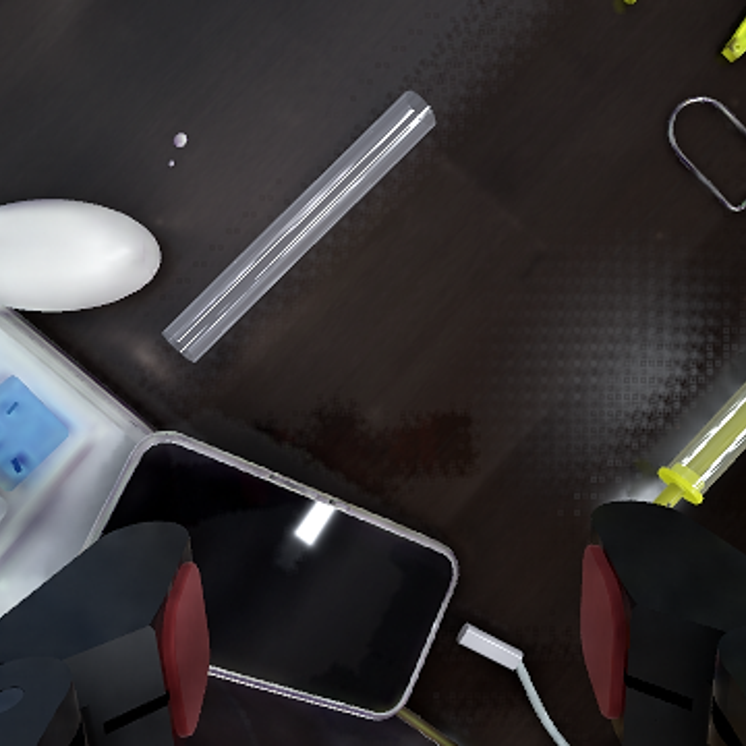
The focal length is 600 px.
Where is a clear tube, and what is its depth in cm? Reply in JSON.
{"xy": [351, 164], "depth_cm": 25.0}
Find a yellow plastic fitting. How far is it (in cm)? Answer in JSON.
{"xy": [736, 46], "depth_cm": 27.5}
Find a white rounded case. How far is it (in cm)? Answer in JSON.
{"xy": [96, 245], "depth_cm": 22.8}
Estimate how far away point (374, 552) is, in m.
0.253
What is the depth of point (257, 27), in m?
0.263
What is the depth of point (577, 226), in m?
0.277
